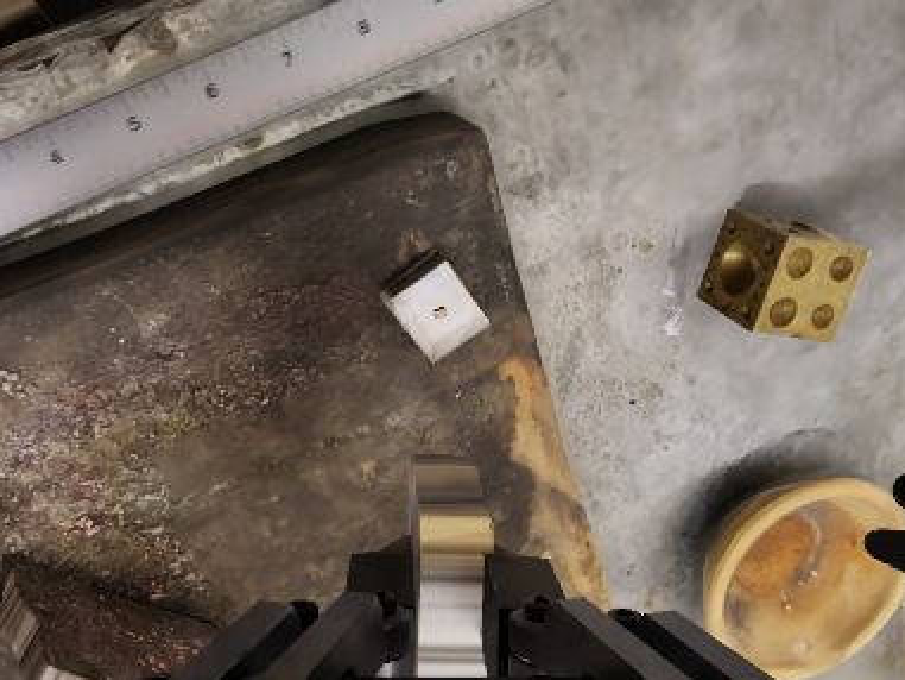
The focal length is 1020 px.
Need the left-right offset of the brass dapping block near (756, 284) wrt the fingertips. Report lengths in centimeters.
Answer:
Right by 11.6 cm
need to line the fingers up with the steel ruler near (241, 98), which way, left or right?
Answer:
Left
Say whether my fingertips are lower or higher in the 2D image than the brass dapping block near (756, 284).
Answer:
Lower
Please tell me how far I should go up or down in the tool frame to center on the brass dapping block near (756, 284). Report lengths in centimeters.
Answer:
Up by 5.1 cm
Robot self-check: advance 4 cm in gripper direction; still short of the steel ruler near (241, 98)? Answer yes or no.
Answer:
Yes
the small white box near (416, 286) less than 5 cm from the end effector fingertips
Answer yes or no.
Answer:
No
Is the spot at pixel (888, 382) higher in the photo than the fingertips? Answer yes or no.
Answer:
Yes
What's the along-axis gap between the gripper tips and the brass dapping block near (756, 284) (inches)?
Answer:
5.4 in
